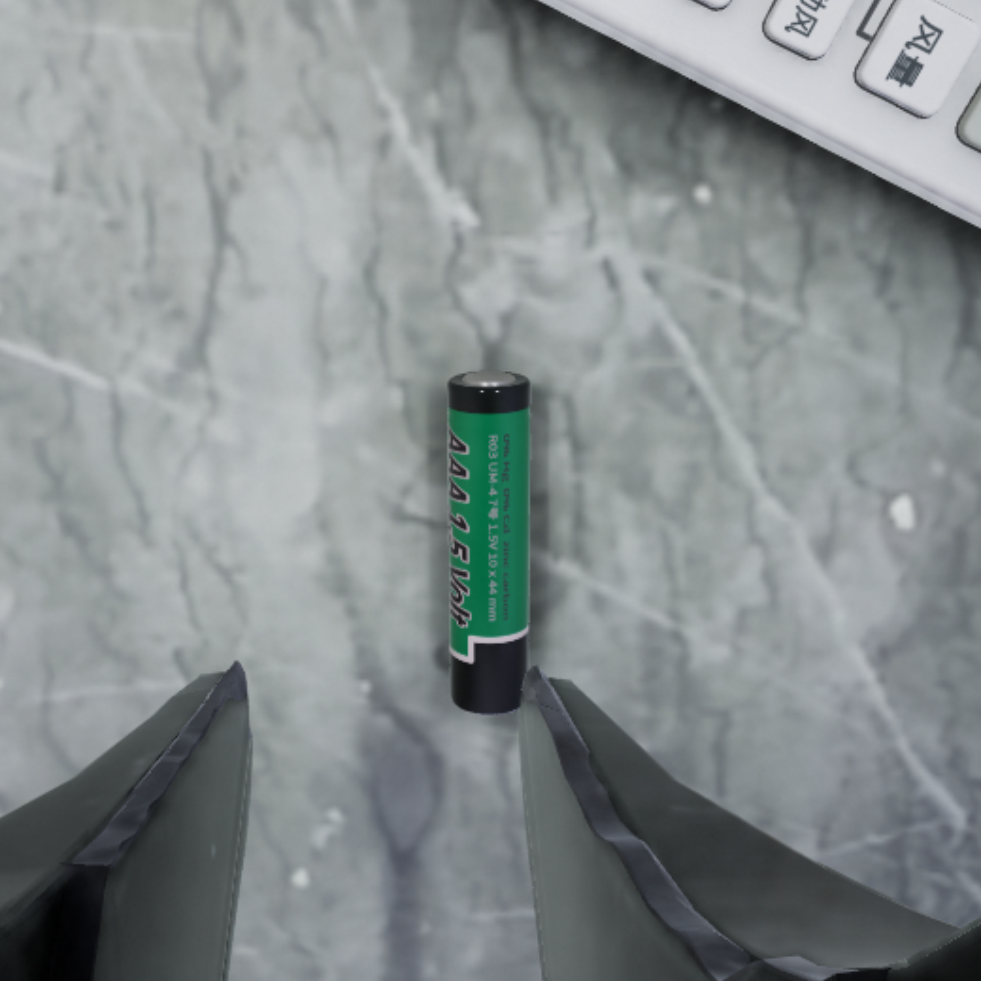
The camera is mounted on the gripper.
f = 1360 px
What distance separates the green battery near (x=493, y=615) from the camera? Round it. 0.17m
